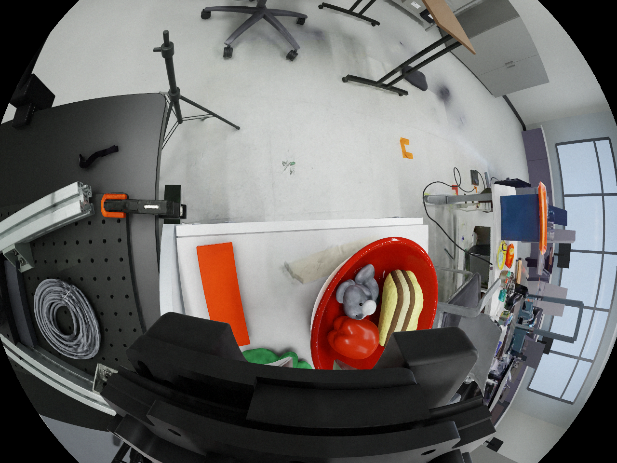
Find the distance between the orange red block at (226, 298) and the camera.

16.7 cm

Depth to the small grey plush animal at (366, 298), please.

19.4 cm

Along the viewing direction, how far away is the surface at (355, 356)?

19.4 cm

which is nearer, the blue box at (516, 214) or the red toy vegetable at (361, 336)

The red toy vegetable

